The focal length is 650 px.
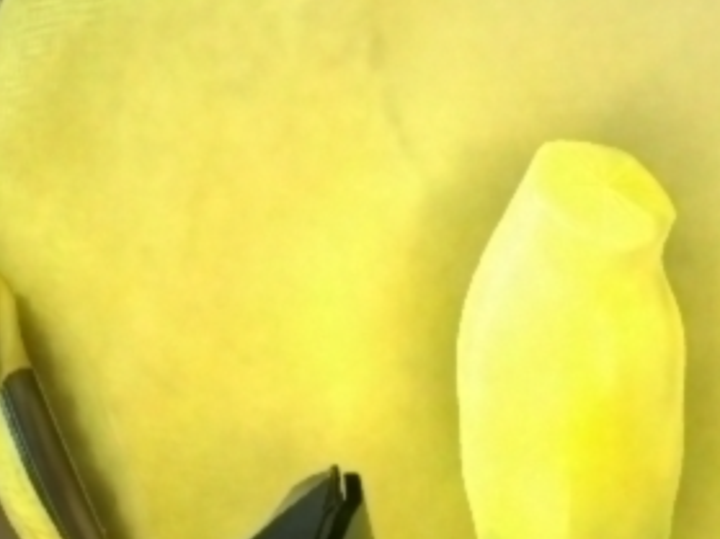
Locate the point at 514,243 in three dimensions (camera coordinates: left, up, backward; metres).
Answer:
(-0.017, 0.003, -0.069)

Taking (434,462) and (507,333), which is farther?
(434,462)

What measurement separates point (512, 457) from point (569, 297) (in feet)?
0.070

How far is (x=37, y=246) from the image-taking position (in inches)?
4.82

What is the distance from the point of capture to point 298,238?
0.108 m

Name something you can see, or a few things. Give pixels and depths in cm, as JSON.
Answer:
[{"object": "yellow toy banana", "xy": [569, 295], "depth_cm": 6.6}]

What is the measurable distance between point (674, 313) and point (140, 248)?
0.301 feet

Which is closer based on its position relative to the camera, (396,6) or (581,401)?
(581,401)

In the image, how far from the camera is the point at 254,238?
0.361ft

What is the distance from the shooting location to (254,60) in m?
0.101

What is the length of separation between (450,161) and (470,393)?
3.8 centimetres

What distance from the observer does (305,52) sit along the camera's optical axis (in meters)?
0.098

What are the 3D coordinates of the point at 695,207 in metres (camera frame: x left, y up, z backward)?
(-0.050, 0.010, -0.088)

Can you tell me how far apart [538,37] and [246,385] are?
0.078 m

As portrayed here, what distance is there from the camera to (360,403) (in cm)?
11.4

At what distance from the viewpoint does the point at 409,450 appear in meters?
0.114

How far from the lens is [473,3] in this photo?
9.0cm
